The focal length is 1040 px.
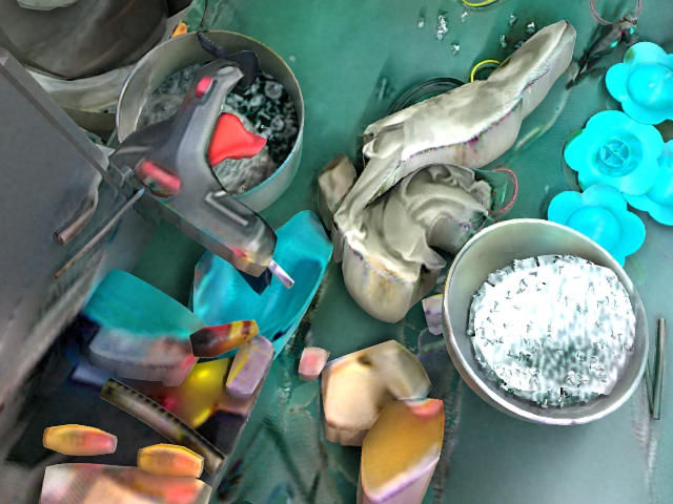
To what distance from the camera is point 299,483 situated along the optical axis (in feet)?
2.590

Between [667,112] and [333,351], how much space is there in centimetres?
33.5

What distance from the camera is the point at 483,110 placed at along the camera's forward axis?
0.836 metres

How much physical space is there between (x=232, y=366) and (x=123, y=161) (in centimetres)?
17.5

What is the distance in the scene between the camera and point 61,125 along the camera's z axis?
64.0 cm

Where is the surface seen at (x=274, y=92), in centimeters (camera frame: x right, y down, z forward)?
(-5.1, -13.2, 85.7)

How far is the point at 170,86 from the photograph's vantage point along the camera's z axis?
86.4 centimetres

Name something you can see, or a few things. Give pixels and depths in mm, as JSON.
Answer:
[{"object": "round tub", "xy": [155, 67], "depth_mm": 846}, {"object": "hot glue gun", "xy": [167, 167], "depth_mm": 767}, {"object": "beige rags", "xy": [383, 249], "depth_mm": 797}, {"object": "thin rods", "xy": [652, 400], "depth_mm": 784}]

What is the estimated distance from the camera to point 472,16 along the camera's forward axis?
89.3cm

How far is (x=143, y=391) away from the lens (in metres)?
0.763

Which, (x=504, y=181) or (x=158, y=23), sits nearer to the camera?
(x=504, y=181)

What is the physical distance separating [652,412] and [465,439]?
142 mm

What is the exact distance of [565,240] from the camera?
775 millimetres

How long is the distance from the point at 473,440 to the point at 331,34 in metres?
0.367

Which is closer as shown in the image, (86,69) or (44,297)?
(44,297)

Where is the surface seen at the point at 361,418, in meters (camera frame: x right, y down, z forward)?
(0.019, 0.125, 0.779)

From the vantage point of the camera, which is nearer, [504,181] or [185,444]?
[185,444]

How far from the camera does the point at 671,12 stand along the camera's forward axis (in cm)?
88.1
